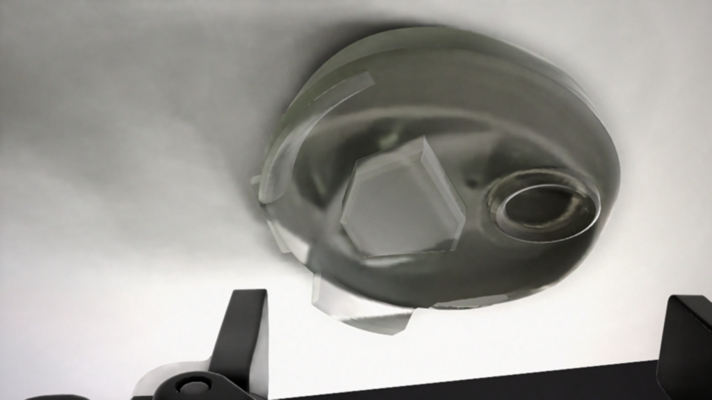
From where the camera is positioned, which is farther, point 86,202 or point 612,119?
point 86,202

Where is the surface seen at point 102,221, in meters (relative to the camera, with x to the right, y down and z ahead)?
(-0.076, 0.007, 0.216)

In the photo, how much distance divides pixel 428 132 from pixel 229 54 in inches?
2.11

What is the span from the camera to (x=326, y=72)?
0.541ft

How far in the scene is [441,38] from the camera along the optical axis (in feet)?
0.529

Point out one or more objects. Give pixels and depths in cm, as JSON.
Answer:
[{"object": "grey lid", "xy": [494, 140], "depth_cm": 17.2}]

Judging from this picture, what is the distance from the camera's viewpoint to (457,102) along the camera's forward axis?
0.167m

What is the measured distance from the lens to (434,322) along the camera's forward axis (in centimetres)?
22.8

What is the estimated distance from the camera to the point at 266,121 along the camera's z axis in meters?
0.190

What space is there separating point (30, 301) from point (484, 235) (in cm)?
15.3

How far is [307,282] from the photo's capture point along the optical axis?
22.3 centimetres

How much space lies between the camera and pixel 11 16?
179 mm

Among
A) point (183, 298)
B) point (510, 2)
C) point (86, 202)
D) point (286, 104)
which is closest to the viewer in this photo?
point (510, 2)

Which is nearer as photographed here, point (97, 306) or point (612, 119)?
point (612, 119)

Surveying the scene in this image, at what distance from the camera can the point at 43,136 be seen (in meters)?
0.200

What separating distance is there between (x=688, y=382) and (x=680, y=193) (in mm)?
63

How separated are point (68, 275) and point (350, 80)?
127 millimetres

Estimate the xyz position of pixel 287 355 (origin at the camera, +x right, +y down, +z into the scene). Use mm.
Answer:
(-23, 53, 244)
